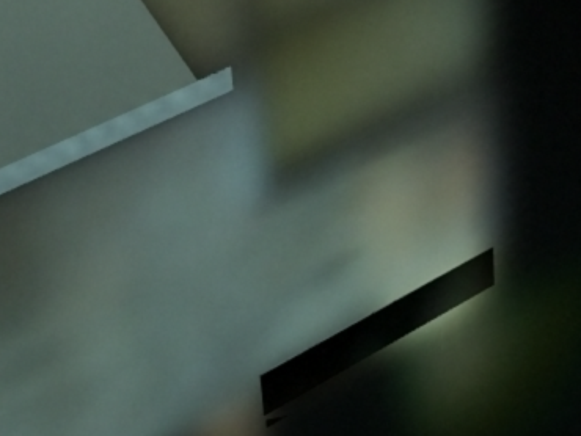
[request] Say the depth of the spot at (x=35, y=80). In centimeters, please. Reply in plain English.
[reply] Approximately 344 cm.
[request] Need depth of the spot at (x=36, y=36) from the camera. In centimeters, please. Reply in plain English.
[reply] It's 340 cm away.
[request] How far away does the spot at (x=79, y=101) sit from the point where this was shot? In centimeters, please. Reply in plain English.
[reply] It's 352 cm away.
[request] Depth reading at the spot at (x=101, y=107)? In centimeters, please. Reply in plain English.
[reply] The camera is 356 cm from the spot at (x=101, y=107).
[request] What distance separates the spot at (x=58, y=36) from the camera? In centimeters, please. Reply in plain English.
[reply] The spot at (x=58, y=36) sits about 344 cm away.
